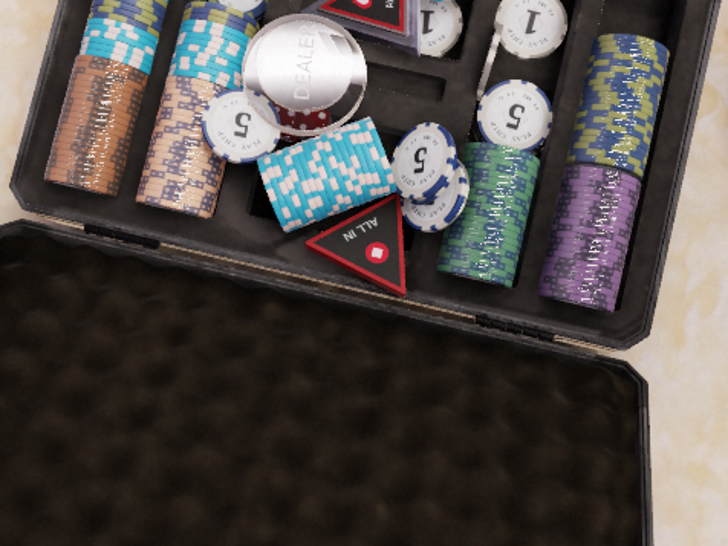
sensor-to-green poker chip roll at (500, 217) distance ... 413 millimetres.
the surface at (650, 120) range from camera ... 420 millimetres.
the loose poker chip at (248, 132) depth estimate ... 423 millimetres.
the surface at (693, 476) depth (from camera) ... 466 millimetres.
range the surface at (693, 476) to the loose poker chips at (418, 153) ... 234 millimetres.
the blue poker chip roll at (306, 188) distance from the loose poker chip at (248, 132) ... 46 millimetres.
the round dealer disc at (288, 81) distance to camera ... 426 millimetres.
